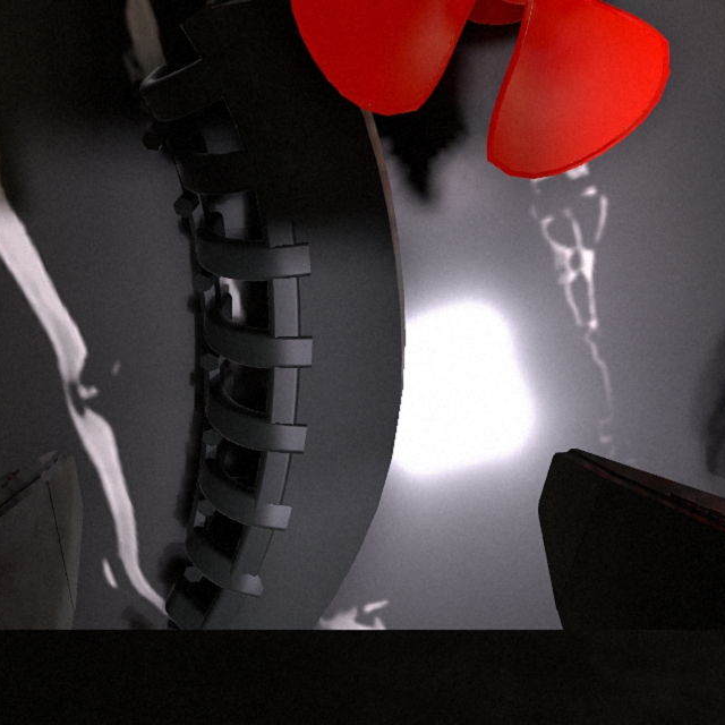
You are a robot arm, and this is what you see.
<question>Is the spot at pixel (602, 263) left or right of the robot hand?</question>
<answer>right</answer>
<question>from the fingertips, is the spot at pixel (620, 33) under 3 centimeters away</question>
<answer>no</answer>
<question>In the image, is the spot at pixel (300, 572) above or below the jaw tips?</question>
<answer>below</answer>
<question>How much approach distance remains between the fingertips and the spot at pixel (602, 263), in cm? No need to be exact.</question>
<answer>5 centimeters</answer>
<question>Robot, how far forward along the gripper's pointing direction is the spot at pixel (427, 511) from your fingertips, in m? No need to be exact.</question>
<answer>0.03 meters</answer>
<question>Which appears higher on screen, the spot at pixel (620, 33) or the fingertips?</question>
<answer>the spot at pixel (620, 33)</answer>
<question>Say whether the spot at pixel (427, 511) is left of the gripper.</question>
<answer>no</answer>
